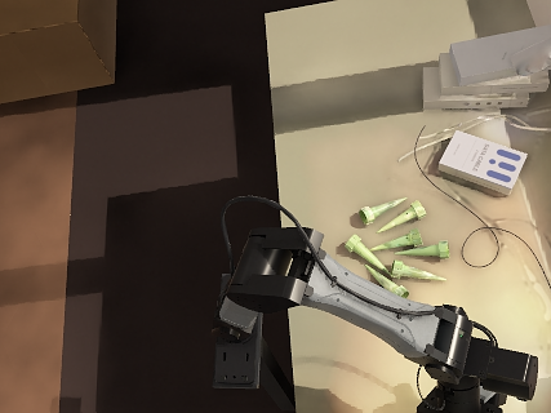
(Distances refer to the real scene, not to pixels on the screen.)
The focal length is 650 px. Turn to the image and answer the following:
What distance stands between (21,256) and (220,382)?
131.0 centimetres

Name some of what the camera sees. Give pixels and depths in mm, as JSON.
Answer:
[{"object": "white box", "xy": [494, 168], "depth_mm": 1233}]

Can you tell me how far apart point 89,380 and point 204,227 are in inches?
23.14

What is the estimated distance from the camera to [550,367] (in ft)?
3.568

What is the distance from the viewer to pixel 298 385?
113.2cm

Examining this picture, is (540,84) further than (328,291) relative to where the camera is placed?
Yes

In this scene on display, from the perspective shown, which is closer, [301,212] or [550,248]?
[550,248]

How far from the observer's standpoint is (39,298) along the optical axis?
210.5cm

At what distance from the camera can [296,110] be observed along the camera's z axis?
139.1cm

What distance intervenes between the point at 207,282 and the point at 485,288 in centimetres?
106.6

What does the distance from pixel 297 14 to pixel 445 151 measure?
0.501 metres

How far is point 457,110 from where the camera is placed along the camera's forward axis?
1333 mm

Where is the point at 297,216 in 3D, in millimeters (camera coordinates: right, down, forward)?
(43, 19, 1278)

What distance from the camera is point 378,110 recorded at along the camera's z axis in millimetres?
1361

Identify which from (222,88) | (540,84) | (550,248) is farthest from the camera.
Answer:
(222,88)

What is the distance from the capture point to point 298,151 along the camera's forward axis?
1.344 meters

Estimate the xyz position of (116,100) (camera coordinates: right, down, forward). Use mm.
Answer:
(-594, -399, 2429)

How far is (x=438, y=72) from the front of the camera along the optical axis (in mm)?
1345
